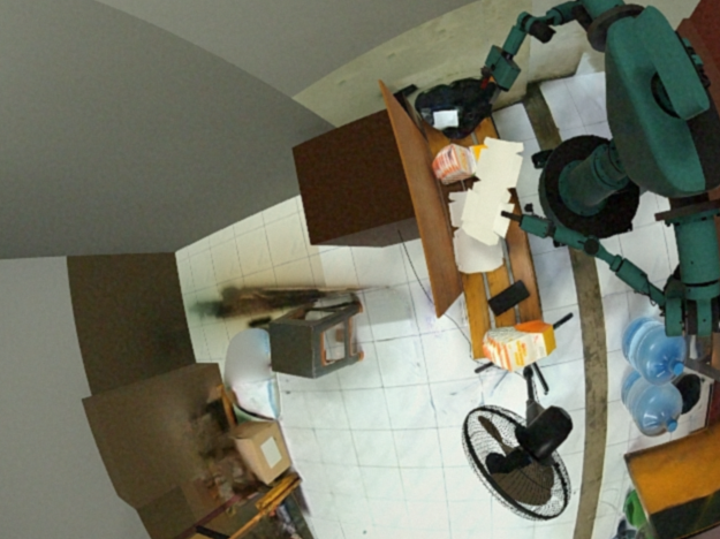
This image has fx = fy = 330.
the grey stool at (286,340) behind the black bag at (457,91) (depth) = 486 mm
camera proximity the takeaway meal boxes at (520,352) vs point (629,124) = point (629,124)
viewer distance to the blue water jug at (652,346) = 1051 mm
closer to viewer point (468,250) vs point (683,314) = point (683,314)
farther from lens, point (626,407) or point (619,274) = point (626,407)
